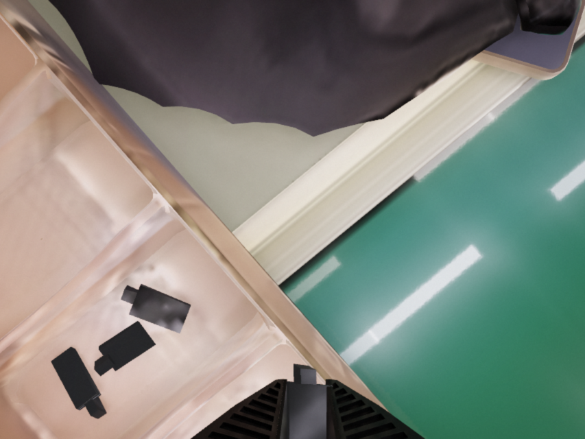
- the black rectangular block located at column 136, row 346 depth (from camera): 19.2 centimetres
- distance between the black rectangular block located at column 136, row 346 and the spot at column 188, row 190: 9.1 centimetres
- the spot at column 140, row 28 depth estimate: 17.8 centimetres
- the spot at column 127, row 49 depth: 18.2 centimetres
